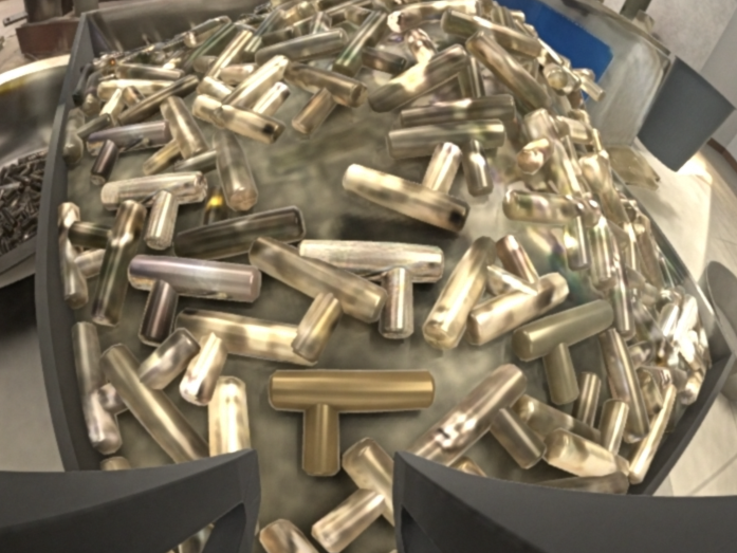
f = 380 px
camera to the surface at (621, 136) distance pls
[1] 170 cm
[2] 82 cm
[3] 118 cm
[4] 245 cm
2
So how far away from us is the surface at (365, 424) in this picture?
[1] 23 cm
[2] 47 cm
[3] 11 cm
3
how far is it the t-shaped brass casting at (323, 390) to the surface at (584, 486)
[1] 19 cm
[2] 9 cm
2
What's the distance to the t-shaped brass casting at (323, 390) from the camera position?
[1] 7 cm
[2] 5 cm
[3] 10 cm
3
